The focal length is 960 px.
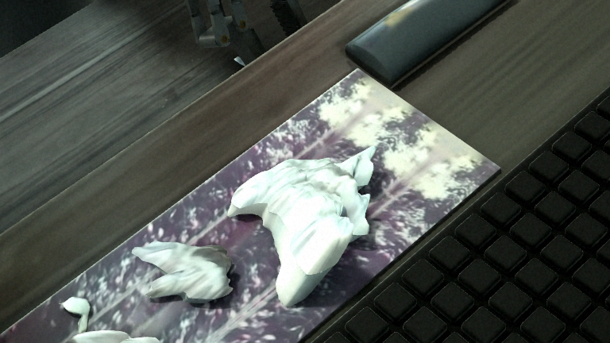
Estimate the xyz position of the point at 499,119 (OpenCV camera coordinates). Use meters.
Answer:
(0.122, -0.033, 0.601)

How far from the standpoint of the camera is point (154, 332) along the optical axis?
52.0 cm

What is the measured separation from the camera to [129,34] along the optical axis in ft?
2.74

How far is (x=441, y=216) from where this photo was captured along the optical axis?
1.819ft

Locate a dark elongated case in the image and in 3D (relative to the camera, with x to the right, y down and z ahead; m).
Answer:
(409, 37), at (0.068, -0.087, 0.625)

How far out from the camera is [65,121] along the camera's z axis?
77.6 cm

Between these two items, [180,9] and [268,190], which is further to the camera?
[180,9]

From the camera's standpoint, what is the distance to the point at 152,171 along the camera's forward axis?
0.59 m

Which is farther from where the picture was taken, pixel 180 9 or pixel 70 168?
pixel 180 9

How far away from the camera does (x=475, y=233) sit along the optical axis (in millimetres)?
522

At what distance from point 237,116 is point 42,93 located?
252 millimetres

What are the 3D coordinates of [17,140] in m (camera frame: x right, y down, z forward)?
(-0.229, -0.025, 0.767)

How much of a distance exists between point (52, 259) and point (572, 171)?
30.5cm

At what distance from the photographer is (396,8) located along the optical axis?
67.1 cm

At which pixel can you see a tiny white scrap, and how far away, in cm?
(72,303), 52.9 cm

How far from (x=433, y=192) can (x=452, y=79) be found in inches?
3.79

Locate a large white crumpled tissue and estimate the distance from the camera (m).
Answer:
(299, 201), 0.542 m

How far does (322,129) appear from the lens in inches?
23.72

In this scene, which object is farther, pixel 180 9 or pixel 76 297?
pixel 180 9

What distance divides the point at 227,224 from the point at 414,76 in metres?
0.16
